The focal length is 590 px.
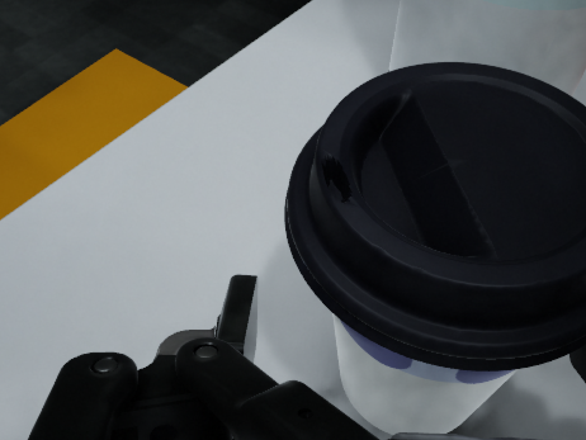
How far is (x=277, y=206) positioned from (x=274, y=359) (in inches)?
2.90

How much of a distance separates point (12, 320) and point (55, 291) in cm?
1.9

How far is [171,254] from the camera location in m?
0.246

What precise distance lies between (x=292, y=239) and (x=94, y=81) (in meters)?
1.433

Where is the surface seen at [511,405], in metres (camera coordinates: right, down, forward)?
(0.076, 0.064, 0.204)

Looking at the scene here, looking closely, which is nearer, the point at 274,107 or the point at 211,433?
the point at 211,433

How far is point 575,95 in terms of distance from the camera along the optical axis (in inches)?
11.91

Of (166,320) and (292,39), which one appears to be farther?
(292,39)

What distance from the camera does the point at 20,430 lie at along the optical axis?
0.201m

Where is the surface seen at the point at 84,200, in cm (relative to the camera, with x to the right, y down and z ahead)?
(-9.5, -0.9, 26.6)

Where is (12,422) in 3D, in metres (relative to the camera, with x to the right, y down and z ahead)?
(-0.099, 0.071, 0.203)

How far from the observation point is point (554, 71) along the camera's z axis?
9.43 inches

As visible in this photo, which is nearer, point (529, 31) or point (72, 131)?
point (529, 31)

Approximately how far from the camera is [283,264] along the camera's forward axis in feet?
0.794

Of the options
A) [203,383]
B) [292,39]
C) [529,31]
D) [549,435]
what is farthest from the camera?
[292,39]

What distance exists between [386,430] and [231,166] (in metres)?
0.139

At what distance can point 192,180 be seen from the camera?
10.71 inches

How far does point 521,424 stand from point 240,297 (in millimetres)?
119

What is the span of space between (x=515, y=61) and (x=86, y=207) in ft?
0.630

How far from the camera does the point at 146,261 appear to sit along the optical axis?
9.61 inches

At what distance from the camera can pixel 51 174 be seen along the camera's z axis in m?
1.253

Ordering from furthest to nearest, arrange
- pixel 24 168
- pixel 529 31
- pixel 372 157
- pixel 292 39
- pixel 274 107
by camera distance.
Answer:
pixel 24 168
pixel 292 39
pixel 274 107
pixel 529 31
pixel 372 157

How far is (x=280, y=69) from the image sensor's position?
321 millimetres
